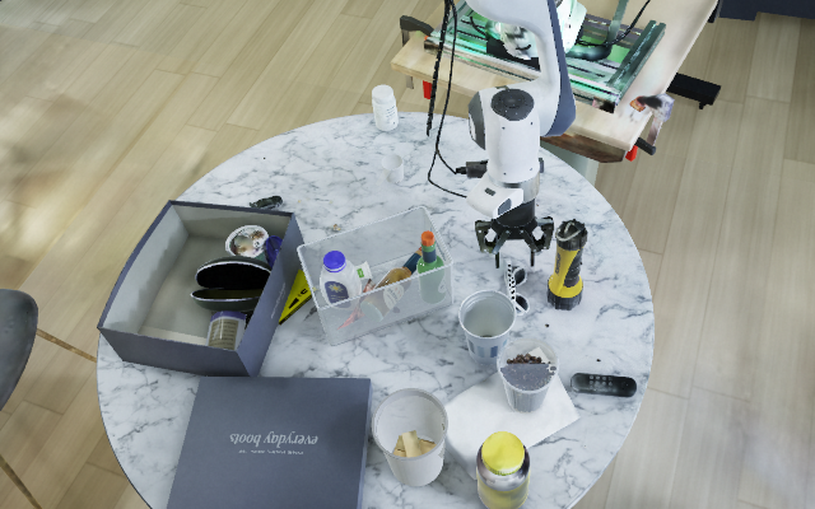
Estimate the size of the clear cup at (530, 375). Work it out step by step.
Real span ≈ 9.3 cm
Edge pixels: (496, 359), (550, 385)
Span in pixels = sqrt((550 - 496)^2 + (385 - 359)^2) = 60 px
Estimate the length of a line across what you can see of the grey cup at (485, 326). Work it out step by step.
Real span ≈ 9.0 cm
Edge pixels: (458, 316), (509, 335)
Span in pixels = sqrt((509 - 458)^2 + (335 - 316)^2) = 54 px
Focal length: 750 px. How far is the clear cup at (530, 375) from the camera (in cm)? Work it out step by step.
Depth = focal length * real span / span in pixels = 750 * 9.3 / 60 = 116.3 cm
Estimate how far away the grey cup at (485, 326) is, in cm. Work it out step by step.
Depth = focal length * real span / span in pixels = 750 * 9.0 / 54 = 125.0 cm
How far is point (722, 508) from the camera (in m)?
1.844
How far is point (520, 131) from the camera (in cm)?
116.4
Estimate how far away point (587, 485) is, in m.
1.180
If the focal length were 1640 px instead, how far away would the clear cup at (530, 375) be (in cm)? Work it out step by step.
Depth = focal length * real span / span in pixels = 1640 * 9.3 / 60 = 254.2 cm
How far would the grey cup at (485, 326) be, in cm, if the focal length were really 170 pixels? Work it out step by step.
Depth = focal length * real span / span in pixels = 170 * 9.0 / 54 = 28.3 cm
